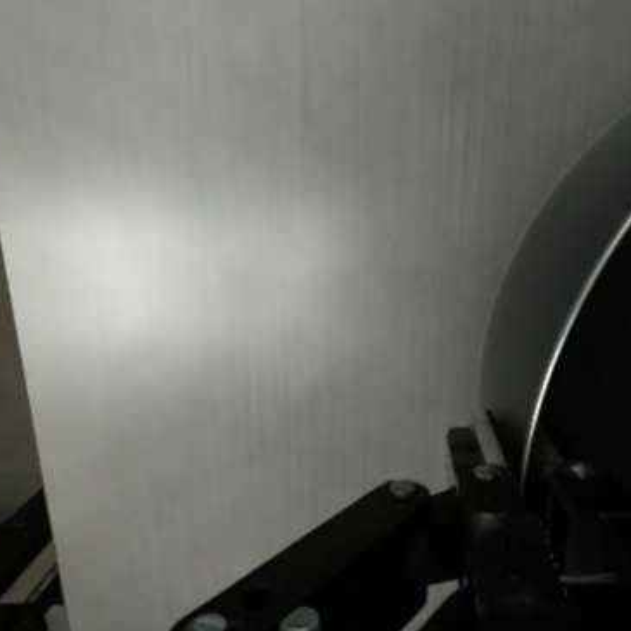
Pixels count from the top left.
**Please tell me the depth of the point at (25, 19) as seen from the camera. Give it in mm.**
231

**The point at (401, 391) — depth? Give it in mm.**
243

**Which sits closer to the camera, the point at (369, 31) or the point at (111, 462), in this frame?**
point at (369, 31)

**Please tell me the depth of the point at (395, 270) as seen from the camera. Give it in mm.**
232

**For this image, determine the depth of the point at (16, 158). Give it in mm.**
243

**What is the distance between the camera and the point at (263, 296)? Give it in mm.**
242

